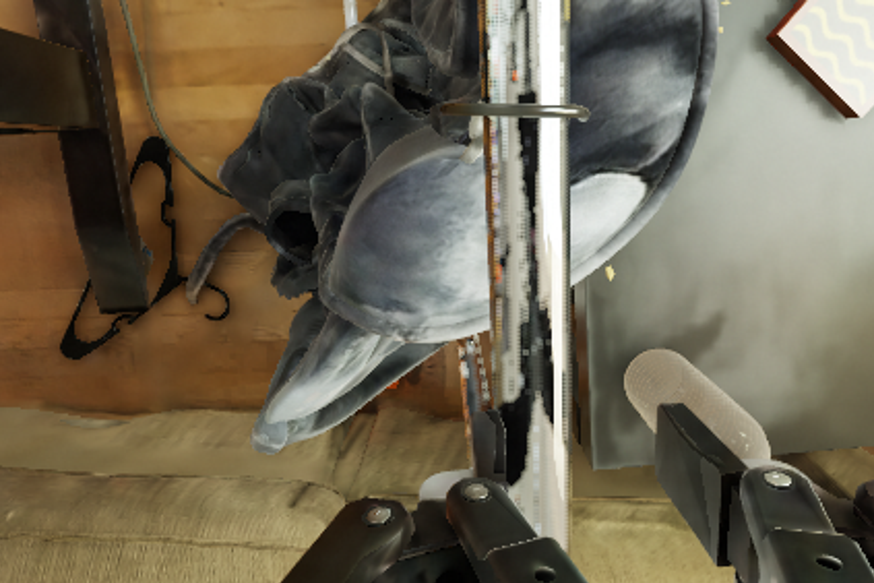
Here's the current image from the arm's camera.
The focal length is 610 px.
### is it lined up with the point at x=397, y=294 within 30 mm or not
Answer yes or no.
No.

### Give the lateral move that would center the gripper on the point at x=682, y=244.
Right by 182 mm.

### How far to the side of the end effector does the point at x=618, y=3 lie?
Right by 29 mm.

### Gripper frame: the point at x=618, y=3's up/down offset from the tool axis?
Up by 127 mm.

